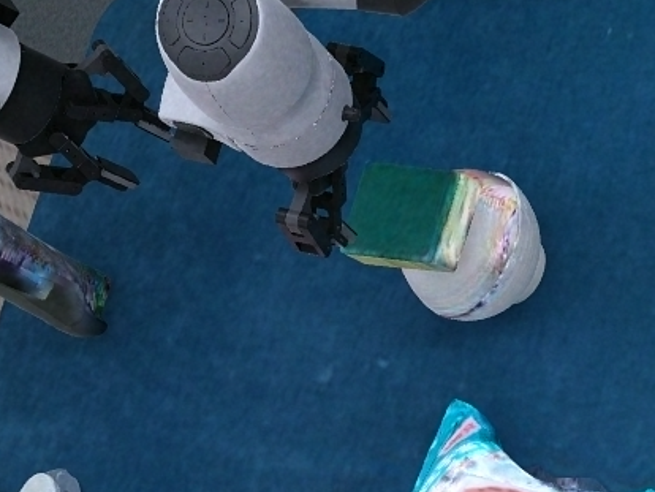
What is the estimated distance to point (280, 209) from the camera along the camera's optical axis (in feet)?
7.86

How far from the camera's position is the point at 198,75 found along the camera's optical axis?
2.19 meters

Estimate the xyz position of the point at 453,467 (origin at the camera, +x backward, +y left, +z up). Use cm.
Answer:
(-255.6, -9.3, -16.4)

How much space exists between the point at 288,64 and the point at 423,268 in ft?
1.27

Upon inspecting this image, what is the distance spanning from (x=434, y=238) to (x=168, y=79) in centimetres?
28.1

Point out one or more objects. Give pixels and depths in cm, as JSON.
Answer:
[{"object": "round bowl", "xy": [530, 252], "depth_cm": 259.5}]

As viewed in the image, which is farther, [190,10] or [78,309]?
[78,309]

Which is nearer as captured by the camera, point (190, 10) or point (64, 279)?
point (190, 10)

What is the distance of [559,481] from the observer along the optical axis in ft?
8.36

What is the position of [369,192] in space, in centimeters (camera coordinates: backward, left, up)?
(-261.1, -3.2, 4.1)

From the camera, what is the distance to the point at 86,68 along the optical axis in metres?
2.70

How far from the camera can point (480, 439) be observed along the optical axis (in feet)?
8.46

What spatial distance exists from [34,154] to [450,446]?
415mm

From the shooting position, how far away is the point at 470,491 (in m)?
2.54

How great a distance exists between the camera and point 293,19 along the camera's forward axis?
2.23 meters

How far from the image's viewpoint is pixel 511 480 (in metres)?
2.54

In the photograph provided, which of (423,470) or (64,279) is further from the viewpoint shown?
(64,279)
